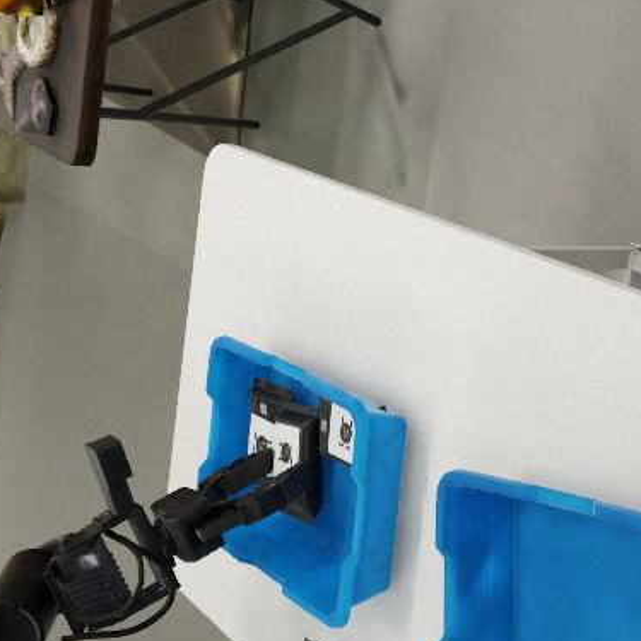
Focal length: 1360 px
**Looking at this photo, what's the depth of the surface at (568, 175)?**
By my estimate, the surface at (568, 175) is 2.26 m from the camera.

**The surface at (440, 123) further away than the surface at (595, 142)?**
Yes

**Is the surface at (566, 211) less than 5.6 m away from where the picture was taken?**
Yes

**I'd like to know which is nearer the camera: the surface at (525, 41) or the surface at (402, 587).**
Out of the surface at (525, 41) and the surface at (402, 587), closest to the camera is the surface at (402, 587).

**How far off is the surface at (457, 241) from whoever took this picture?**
The surface at (457, 241) is at a depth of 1.33 m.

